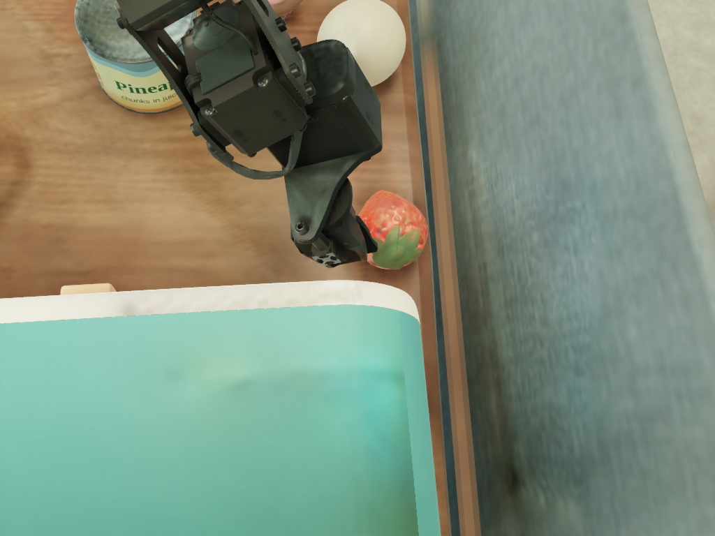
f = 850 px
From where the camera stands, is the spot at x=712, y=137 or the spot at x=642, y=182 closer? The spot at x=642, y=182.
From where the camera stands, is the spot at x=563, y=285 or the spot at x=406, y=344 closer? The spot at x=406, y=344.
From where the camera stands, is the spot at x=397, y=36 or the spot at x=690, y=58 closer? The spot at x=397, y=36.
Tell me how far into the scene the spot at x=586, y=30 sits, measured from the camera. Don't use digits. Three hundred ninety-eight millimetres.
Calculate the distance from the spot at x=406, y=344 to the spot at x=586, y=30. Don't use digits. One hundred eighty-seven millimetres.
